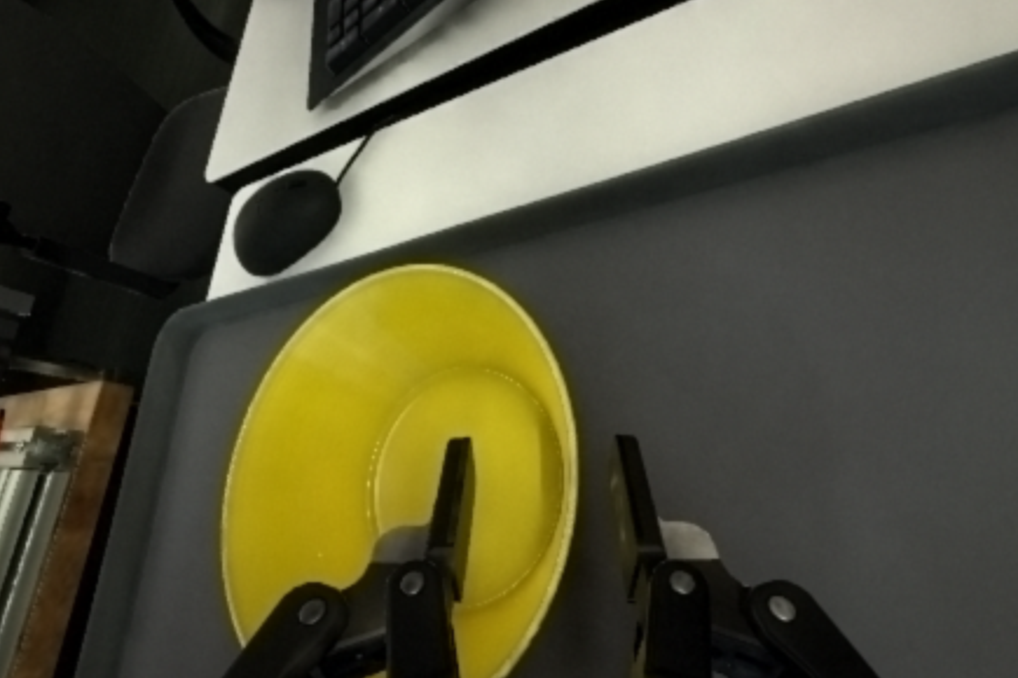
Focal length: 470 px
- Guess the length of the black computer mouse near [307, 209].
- 9.3 centimeters.
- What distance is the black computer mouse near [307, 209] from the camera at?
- 33.7 centimeters.
